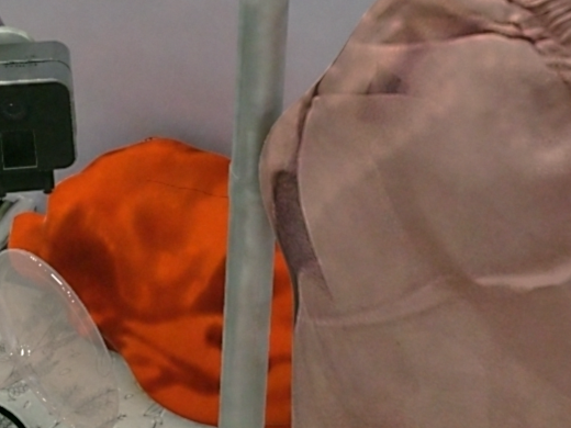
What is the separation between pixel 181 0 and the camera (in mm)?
1807

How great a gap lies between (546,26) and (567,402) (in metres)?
0.189

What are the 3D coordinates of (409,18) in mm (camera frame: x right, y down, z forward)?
(48, -77, 1440)

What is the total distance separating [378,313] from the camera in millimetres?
1534

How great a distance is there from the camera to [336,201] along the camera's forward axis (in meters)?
1.505

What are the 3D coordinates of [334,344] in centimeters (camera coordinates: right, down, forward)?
(2.1, 5.5, 155.9)

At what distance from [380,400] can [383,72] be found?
6.82 inches

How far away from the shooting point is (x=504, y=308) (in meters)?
1.508

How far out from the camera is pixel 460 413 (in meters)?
1.550

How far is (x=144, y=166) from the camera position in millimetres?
1846

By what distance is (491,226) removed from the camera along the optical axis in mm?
1481

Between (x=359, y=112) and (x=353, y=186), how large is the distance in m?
0.038

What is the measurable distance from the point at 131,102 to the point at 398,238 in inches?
15.26

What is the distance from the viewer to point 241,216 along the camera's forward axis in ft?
5.107

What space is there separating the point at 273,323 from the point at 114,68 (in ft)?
0.539

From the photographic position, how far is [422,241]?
1500 mm

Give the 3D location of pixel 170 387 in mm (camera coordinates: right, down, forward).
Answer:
(-56, 86, 1811)
